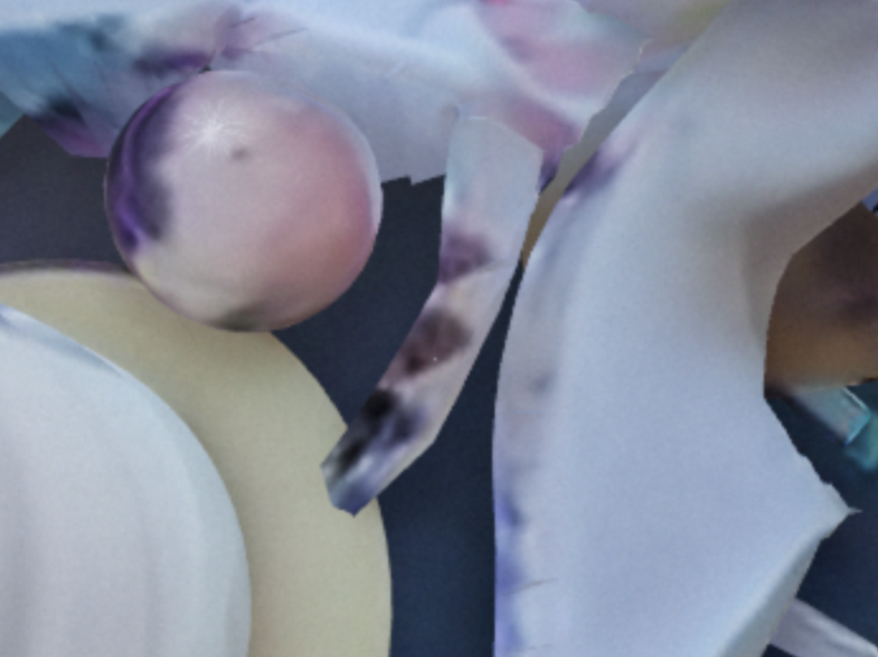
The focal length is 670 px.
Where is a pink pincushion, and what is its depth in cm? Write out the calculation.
Location: (186, 173)
Opposite edges: (117, 139), (365, 262)
Apparent size = sqrt((365 - 117)^2 + (262 - 139)^2) = 277 px
Physical size: about 4.3 cm
Distance = focal length * physical size / apparent size = 670 * 4.3 / 277 = 10.4 cm
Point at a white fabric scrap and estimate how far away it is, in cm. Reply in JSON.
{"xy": [589, 468], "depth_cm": 9.1}
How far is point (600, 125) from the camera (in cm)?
14.3
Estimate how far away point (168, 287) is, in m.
0.10
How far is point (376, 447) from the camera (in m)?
0.10
